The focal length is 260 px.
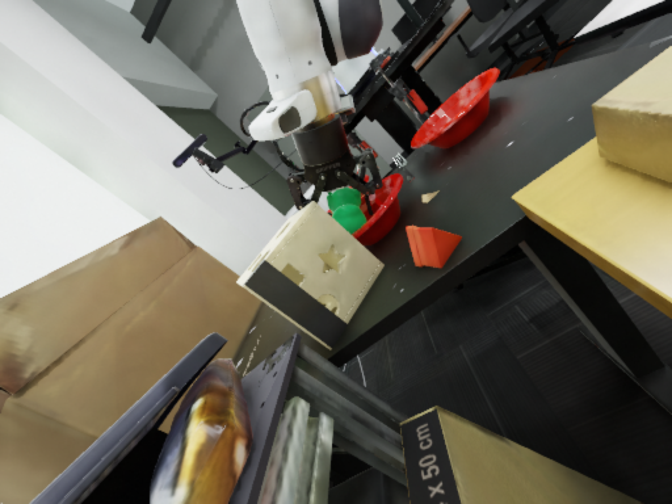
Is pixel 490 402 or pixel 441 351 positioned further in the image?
pixel 441 351

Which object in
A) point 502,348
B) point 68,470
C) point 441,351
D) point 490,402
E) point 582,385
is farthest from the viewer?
point 441,351

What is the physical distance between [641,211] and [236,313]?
0.79 meters

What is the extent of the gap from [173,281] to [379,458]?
24.85 inches

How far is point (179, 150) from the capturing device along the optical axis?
178.6cm

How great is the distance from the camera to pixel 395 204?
44.0 centimetres

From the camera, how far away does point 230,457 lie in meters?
0.16

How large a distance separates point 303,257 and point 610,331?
2.226ft

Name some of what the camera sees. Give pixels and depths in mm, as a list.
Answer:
- red block (424, 251): 294 mm
- wooden shape sorter box (309, 281): 336 mm
- empty red bowl (449, 116): 546 mm

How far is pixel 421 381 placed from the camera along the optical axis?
109.9 centimetres

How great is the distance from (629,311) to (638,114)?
92.4cm

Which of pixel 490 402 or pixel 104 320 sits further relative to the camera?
pixel 490 402

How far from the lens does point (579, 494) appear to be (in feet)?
0.95

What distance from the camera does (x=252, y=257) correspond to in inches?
69.14

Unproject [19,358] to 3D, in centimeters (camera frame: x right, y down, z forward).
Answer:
(-47.8, 16.1, 39.5)

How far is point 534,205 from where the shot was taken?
0.20 metres

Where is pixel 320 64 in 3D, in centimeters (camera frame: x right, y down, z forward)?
(-1.8, -22.5, 31.6)

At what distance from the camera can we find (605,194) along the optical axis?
0.17m
